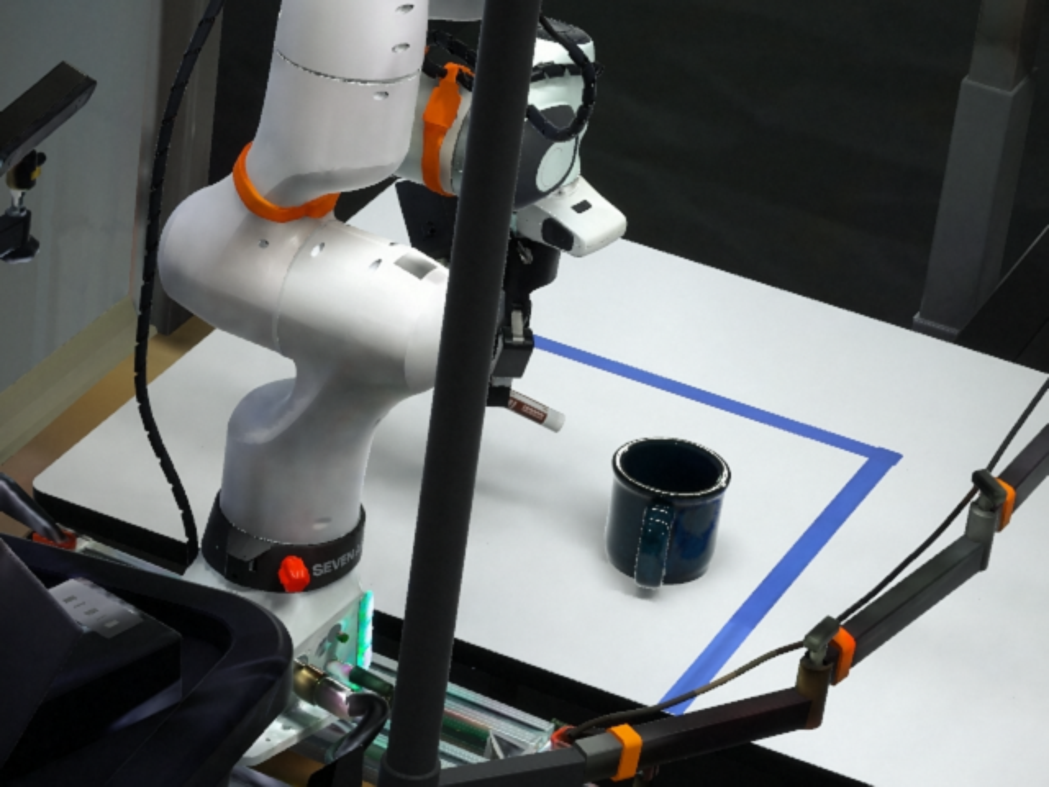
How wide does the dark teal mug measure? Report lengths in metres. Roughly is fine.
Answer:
0.1
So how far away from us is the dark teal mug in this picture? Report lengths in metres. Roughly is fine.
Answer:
3.6
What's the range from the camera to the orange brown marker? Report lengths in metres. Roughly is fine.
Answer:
3.6
